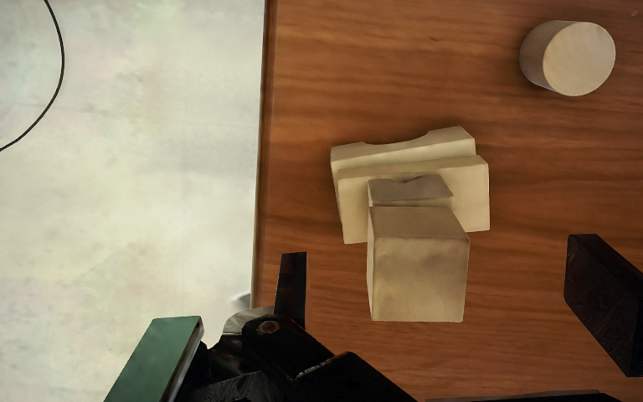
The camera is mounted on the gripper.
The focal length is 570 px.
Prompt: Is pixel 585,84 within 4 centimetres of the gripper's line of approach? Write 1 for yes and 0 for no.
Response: 0

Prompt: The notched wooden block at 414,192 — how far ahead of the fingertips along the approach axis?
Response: around 4.0 centimetres

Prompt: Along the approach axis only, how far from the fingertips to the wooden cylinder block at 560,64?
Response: around 7.4 centimetres

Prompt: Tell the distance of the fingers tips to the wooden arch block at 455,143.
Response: around 8.1 centimetres

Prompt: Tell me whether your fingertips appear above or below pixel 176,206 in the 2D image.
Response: below

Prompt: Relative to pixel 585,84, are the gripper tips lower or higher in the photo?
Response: lower

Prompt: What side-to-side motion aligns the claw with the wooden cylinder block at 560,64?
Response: right 6.2 centimetres

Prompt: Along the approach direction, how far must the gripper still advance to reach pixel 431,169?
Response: around 6.1 centimetres

